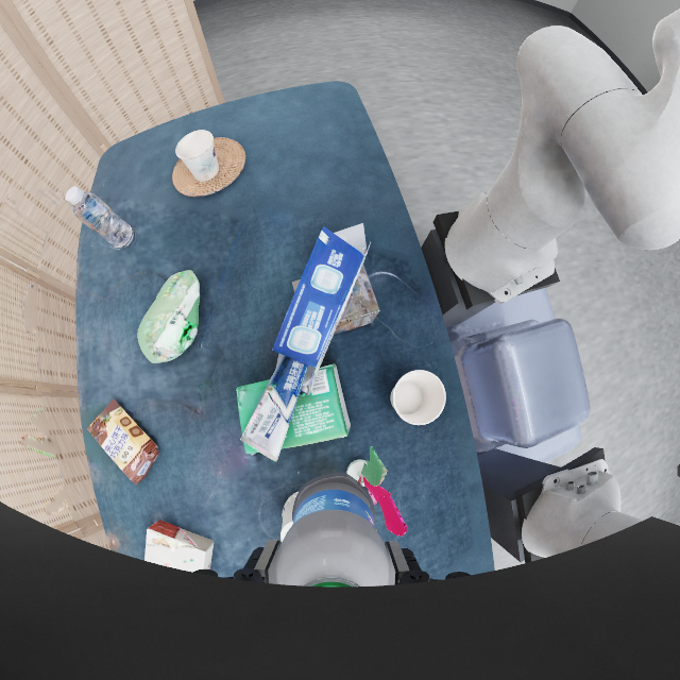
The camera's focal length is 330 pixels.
please estimate depth for the woven coaster at (x=183, y=180)
(in centimeters) A rough figure will do. Say it as you would aloud.
Answer: fifty-six centimetres
How far is the blue toothpaste box at (x=313, y=309) from me, looking through this camera? (in centimeters) A rough figure will do. Say it as you would aloud.
Answer: forty-one centimetres
Tell me: the spot at (x=103, y=199) or the green snack packet at (x=174, y=332), which is nearer the camera?
Answer: the green snack packet at (x=174, y=332)
Camera distance of the spot at (x=421, y=135)? (in centimeters) A rough figure will do. Say it as you would aloud.
Answer: one hundred forty-five centimetres
